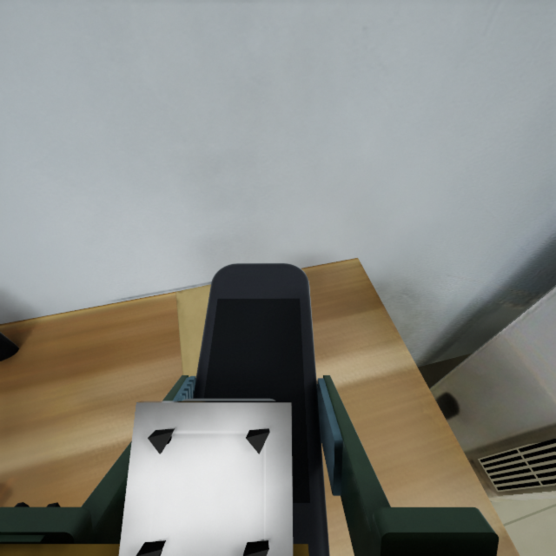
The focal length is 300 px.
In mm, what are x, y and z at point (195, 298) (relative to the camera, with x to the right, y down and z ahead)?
(-80, 20, 292)

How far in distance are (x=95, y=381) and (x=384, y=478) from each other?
1.188 feet

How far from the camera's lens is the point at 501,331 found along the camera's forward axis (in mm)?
681

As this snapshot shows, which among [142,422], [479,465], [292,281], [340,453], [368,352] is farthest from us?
[479,465]

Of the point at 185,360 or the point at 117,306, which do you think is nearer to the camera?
the point at 185,360

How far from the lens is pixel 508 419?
2.346ft

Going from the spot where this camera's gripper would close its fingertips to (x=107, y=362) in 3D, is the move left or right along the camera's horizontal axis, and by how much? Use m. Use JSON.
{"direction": "left", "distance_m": 0.217}

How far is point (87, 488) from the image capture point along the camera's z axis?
1.021 feet

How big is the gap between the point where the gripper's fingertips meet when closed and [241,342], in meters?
0.03

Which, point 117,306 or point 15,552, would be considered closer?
point 15,552

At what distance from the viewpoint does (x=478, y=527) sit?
0.07 m

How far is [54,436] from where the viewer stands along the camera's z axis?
341 mm

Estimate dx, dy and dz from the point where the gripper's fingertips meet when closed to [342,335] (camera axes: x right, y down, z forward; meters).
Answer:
(0.104, 0.022, 0.275)

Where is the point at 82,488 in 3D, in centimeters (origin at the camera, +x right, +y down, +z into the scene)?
(-20.4, 22.0, 31.1)

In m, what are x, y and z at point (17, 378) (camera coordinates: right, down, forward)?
(-0.335, 0.129, 0.383)

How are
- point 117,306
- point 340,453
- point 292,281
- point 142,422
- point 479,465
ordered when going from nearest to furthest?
point 142,422 → point 340,453 → point 292,281 → point 117,306 → point 479,465

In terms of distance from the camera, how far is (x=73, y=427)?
0.35 meters

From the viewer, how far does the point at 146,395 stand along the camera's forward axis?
371 mm

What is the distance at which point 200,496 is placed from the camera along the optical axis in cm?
4.8

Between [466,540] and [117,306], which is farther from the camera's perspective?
[117,306]

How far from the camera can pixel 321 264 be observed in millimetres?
511

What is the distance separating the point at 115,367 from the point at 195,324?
7.80 inches

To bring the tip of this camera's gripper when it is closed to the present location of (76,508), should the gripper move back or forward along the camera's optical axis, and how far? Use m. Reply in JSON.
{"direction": "back", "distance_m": 0.080}

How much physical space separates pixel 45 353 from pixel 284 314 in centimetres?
40.6

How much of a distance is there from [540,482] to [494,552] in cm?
90.1

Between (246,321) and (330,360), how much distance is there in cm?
26.8

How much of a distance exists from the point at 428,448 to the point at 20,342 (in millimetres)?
544
